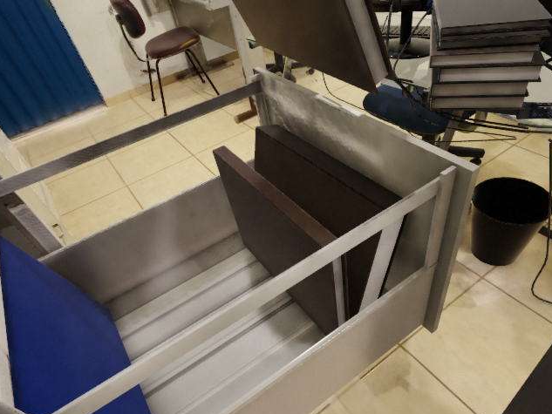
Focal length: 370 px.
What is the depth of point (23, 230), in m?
0.56
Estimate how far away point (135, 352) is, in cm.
59.2
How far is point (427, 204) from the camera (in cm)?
43.2
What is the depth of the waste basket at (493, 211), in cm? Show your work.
Actual span ≈ 34.6 cm
Edges: (507, 264), (511, 177)
Apparent span = √((511 − 507)² + (264 − 177)²) = 87 px
Distance from the camera = focal length × actual span / apparent span = 370 × 34.6 / 87 = 147.1 cm
